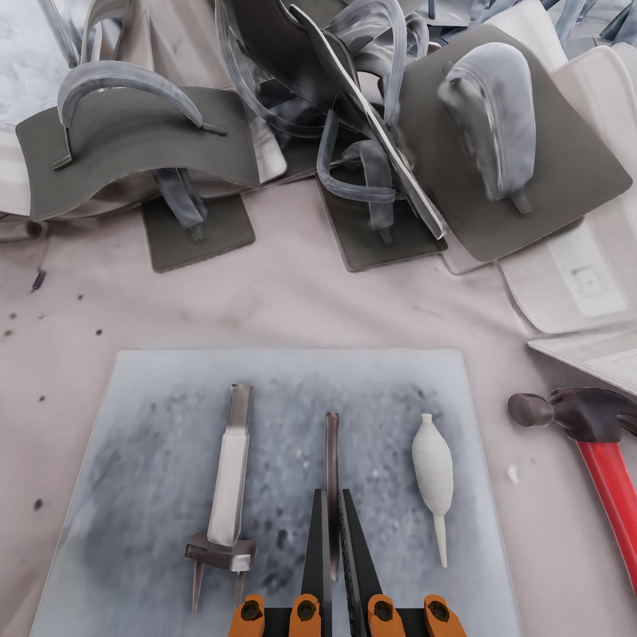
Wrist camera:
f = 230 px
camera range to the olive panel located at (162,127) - 8.9 inches
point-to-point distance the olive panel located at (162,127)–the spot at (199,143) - 1.4 inches
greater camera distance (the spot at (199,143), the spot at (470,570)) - the spot at (199,143)
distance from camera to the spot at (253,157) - 10.6 inches
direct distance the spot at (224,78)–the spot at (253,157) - 4.4 inches
